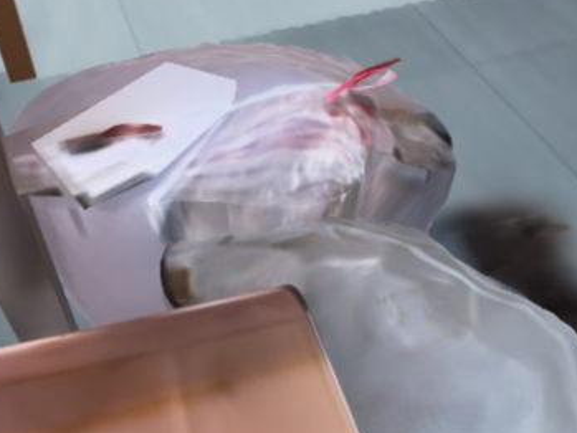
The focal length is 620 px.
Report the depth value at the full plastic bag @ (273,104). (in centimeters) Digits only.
48
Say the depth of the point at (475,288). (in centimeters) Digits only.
47
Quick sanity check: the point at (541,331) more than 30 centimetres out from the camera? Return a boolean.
true
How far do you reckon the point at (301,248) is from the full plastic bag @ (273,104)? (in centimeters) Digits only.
11
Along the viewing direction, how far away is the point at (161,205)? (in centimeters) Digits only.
46
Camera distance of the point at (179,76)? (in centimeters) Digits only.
51
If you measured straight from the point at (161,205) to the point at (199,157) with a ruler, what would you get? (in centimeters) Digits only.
5
